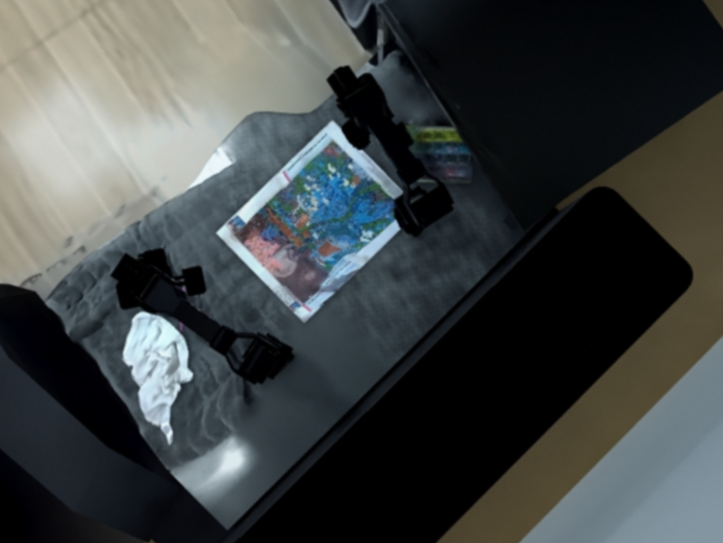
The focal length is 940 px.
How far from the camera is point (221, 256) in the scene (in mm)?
2247

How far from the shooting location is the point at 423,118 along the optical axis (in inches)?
89.22

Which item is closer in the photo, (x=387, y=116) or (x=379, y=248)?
(x=387, y=116)

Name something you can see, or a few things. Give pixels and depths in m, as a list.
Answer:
- multicolour diamond painting canvas [318, 188]: 2.249 m
- white cloth [157, 349]: 2.214 m

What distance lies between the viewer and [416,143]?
2.218 m

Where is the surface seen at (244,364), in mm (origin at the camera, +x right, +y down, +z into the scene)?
(-226, 179, 1820)

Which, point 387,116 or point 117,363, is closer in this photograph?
point 387,116

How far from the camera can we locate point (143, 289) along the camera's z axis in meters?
1.913

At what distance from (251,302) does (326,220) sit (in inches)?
10.39

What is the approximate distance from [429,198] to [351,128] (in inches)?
12.05

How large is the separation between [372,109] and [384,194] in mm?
410

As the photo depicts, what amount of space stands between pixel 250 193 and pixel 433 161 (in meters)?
0.444

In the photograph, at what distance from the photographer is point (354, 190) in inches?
88.49

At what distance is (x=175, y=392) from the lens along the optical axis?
2.206 m

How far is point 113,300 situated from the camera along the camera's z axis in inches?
87.99

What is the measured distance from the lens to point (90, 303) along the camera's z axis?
222.7cm

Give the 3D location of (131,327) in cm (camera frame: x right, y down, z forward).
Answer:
(-54.0, 13.2, 222.2)
